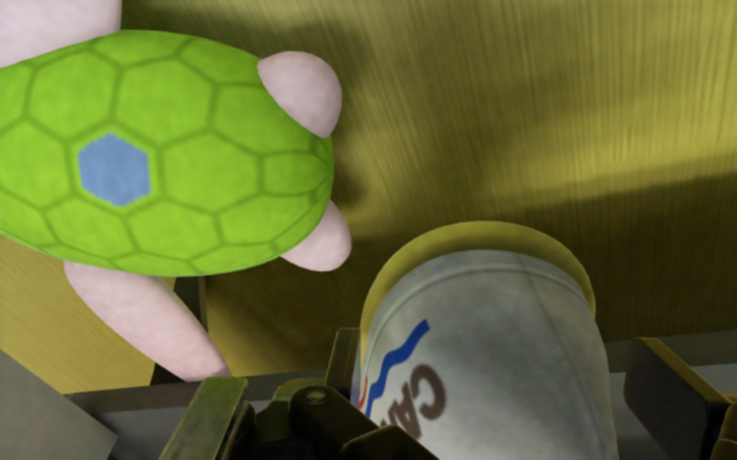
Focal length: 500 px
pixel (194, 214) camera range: 0.193 m
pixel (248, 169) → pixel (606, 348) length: 0.158 m
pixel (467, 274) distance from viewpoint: 0.138 m
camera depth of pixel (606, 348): 0.200 m
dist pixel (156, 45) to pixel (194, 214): 0.067 m
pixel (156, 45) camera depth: 0.194 m
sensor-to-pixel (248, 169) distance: 0.191 m
